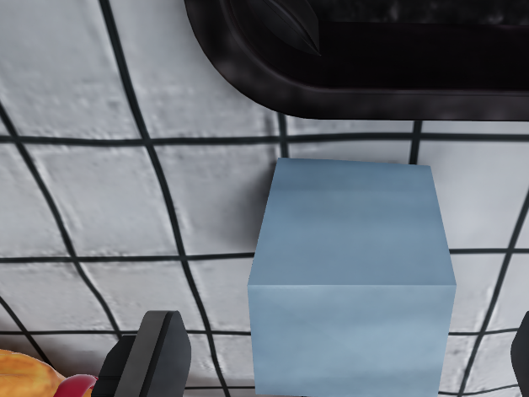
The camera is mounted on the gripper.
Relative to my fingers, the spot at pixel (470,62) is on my right.
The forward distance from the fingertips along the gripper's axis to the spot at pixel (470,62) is 1.1 cm.
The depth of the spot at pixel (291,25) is 8.4 cm.
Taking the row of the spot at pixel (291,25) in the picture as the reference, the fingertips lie below it.
